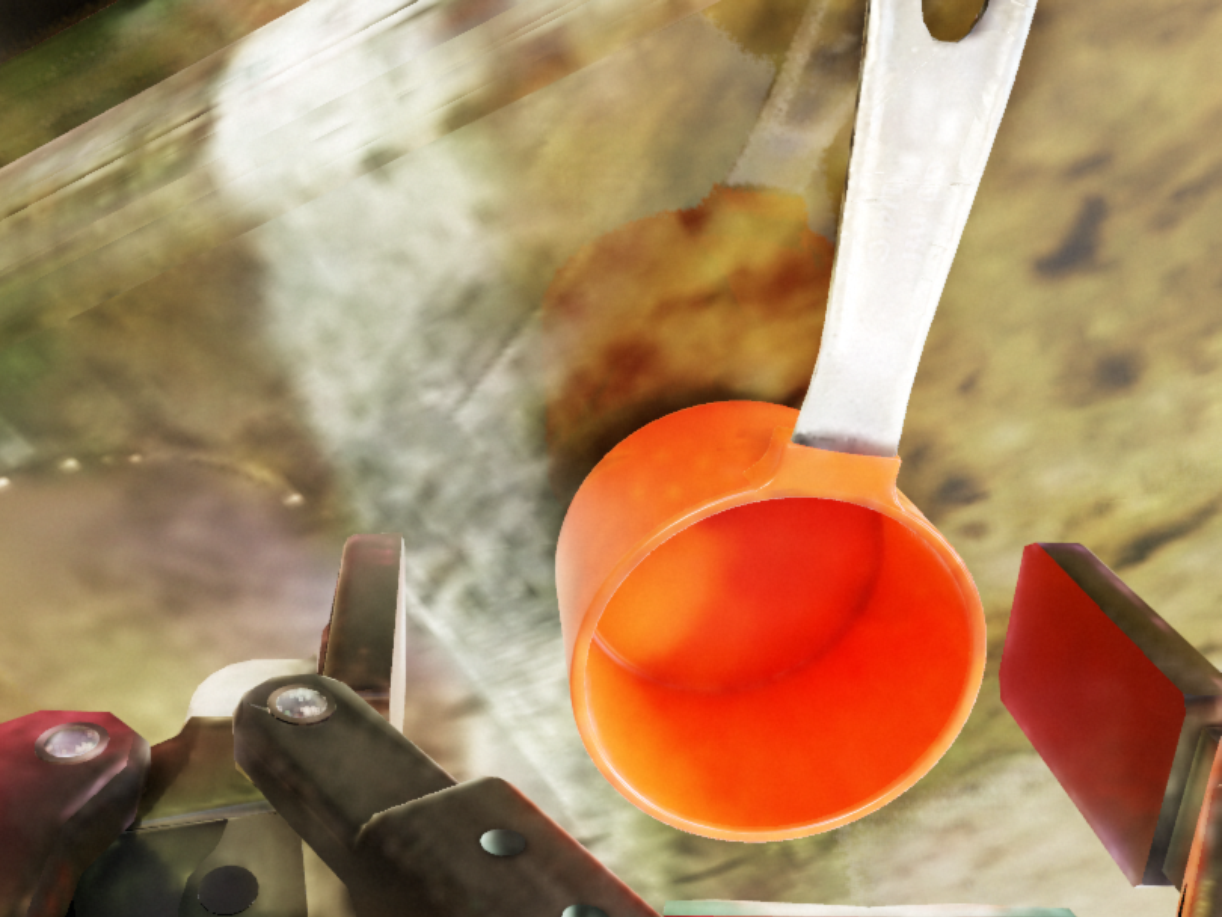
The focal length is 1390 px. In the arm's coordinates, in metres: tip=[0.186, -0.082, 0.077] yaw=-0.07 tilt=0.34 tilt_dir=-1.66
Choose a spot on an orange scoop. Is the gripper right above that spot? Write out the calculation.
Orange scoop: at (736, 608)
Going straight down, the gripper lands at: (668, 434)
Error right in the picture ≈ 0.013 m
Error up in the picture ≈ -0.027 m
Picture right, in the arm's axes = (cos(yaw), sin(yaw)) = (cos(-0.07), sin(-0.07)) = (0.998, -0.070)
Picture up, in the arm's axes = (-sin(yaw), cos(yaw)) = (0.070, 0.998)
Move = error right × picture right + error up × picture up = 0.013 × (0.998, -0.070) + (-0.027) × (0.070, 0.998) = (0.011, -0.028) m
Target = tip + move = (0.186, -0.082) + (0.011, -0.028) = (0.197, -0.110) m
Length of the move = √(0.011² + (-0.028)²) = 0.030 m
Lined up (within 0.02 m)? 0.030 ≥ 0.02, so no
